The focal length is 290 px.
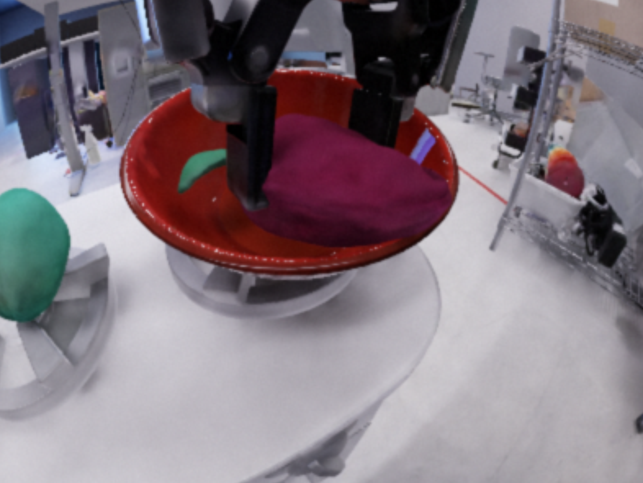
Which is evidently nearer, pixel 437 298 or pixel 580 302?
pixel 437 298

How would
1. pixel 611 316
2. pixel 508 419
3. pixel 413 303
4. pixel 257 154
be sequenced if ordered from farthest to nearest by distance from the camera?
pixel 611 316
pixel 508 419
pixel 413 303
pixel 257 154

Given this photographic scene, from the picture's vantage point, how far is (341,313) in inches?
5.84

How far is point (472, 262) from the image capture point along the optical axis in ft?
2.749

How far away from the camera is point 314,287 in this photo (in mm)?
147

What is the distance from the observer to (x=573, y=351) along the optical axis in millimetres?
542

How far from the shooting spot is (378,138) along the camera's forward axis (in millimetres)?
106

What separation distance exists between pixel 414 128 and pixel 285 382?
0.480 ft

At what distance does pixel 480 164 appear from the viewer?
153.8 cm

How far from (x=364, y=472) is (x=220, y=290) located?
0.479 metres

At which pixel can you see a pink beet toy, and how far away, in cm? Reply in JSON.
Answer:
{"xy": [373, 200], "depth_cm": 7.4}

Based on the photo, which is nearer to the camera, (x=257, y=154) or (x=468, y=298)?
(x=257, y=154)

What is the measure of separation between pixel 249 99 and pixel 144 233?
17.4cm

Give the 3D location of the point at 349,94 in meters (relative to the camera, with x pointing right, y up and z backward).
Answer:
(0.018, 0.097, -0.175)

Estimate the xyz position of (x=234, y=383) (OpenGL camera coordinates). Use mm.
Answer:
(-37, -63, -114)

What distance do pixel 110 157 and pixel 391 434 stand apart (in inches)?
78.41

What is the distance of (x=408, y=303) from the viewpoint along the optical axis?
0.504 feet

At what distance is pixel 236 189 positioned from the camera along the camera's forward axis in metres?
0.089

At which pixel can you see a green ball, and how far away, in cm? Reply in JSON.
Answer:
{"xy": [30, 256], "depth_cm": 7.7}
